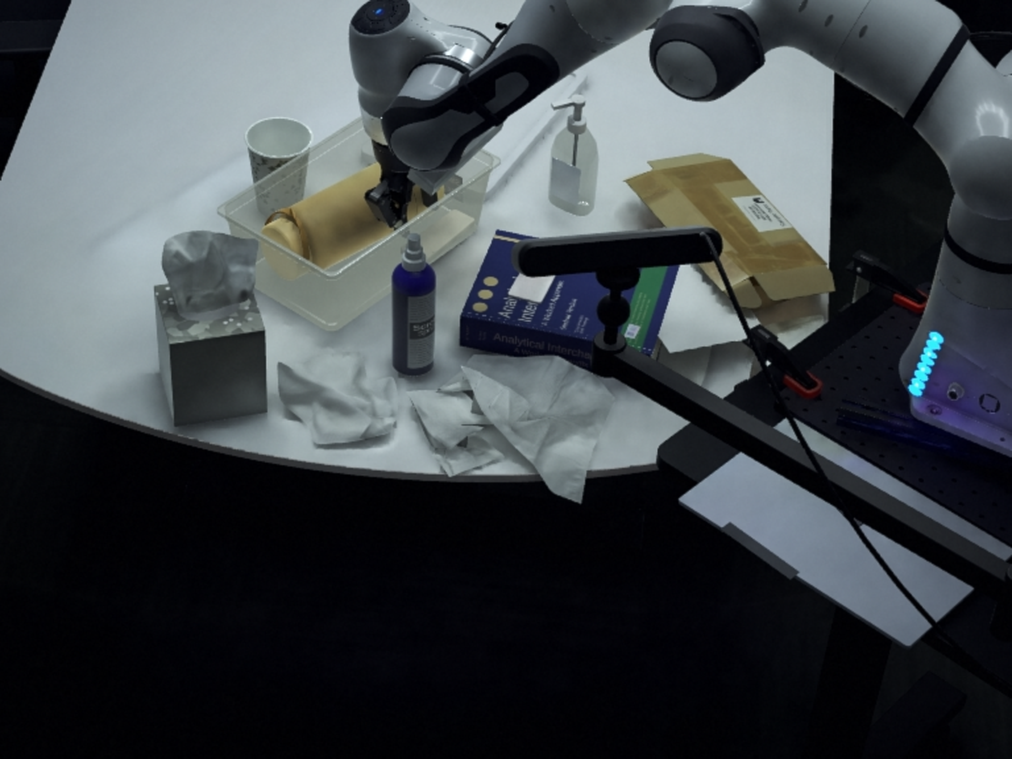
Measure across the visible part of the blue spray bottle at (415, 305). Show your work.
Real size: about 5.2 cm
Edges: (391, 305), (436, 305)
Size in pixels = 436 - 391 = 45 px
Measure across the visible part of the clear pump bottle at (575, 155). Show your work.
Real size: about 6.4 cm
Edges: (550, 154), (599, 156)
Size in pixels = sqrt((599 - 550)^2 + (156 - 154)^2) = 49 px
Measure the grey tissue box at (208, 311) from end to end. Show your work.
Real size: about 22.9 cm
Edges: (202, 230), (218, 420)
Size in pixels = sqrt((218 - 202)^2 + (420 - 230)^2) = 191 px
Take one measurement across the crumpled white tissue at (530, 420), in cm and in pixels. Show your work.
Real size: about 22.9 cm
Edges: (408, 396), (599, 435)
Size in pixels = sqrt((599 - 408)^2 + (435 - 396)^2) = 195 px
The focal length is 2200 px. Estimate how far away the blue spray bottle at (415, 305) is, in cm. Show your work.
Distance from the camera = focal length * real size / size in pixels = 2200 * 5.2 / 45 = 254.2 cm
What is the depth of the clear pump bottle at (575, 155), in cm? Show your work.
Distance from the camera = focal length * real size / size in pixels = 2200 * 6.4 / 49 = 287.3 cm
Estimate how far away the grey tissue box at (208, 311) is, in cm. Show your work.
Distance from the camera = focal length * real size / size in pixels = 2200 * 22.9 / 191 = 263.8 cm
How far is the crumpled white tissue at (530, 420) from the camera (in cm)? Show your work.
Distance from the camera = focal length * real size / size in pixels = 2200 * 22.9 / 195 = 258.4 cm
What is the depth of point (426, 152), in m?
2.464
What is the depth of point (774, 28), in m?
2.193
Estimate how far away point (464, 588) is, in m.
3.368
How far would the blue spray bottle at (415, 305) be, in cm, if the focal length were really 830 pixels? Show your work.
Distance from the camera = focal length * real size / size in pixels = 830 * 5.2 / 45 = 95.9 cm
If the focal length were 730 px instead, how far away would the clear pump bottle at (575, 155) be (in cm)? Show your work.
Distance from the camera = focal length * real size / size in pixels = 730 * 6.4 / 49 = 95.3 cm
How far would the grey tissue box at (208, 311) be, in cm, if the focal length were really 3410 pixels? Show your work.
Distance from the camera = focal length * real size / size in pixels = 3410 * 22.9 / 191 = 408.8 cm
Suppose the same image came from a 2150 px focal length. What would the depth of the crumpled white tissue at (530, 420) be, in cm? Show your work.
Distance from the camera = focal length * real size / size in pixels = 2150 * 22.9 / 195 = 252.5 cm
